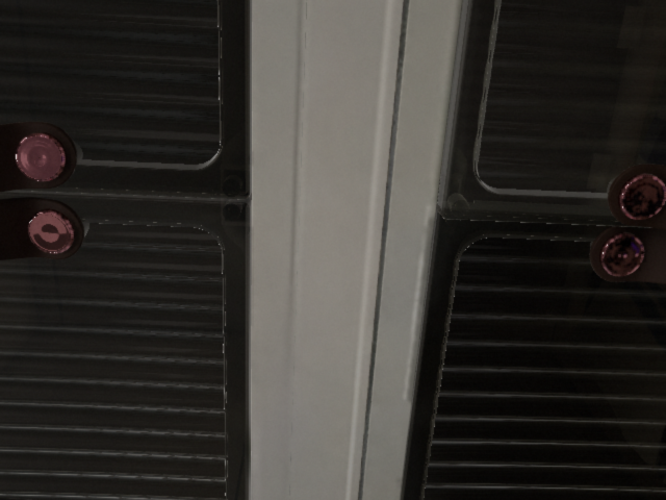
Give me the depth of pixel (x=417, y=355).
Approx. 22.0 cm.

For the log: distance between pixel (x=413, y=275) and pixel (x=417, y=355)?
Approx. 3.3 cm.

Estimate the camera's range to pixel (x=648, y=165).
Approx. 19.0 cm.

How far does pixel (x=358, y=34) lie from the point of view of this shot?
Approx. 17.7 cm.

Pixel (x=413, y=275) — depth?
Approx. 20.7 cm.

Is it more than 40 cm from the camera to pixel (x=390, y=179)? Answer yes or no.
No.

